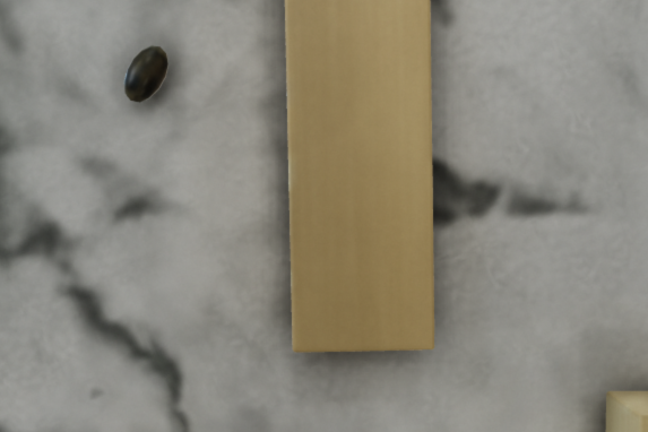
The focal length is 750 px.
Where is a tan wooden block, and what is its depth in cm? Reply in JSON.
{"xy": [374, 174], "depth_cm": 13.0}
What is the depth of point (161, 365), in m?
0.148
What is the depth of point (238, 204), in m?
0.146
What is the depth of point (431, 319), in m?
0.131
